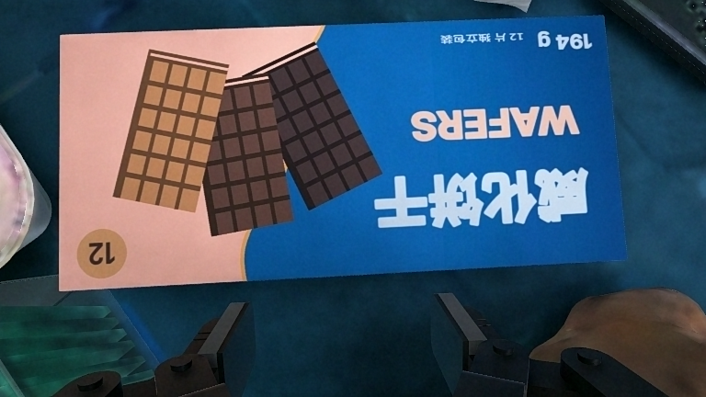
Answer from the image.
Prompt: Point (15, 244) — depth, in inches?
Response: About 5.9 inches.

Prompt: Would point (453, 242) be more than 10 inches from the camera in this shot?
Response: No.

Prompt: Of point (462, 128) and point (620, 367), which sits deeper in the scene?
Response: Point (462, 128).

